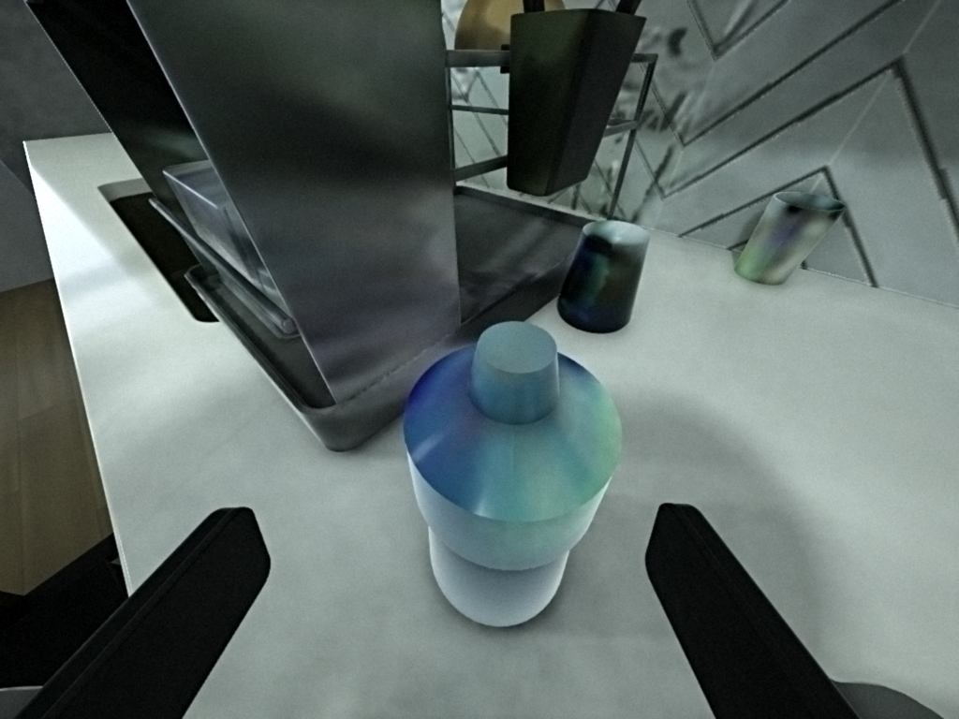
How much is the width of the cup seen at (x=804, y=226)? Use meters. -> About 0.063 metres
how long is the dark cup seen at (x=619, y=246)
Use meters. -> About 0.103 metres
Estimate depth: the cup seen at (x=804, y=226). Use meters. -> About 0.320 metres
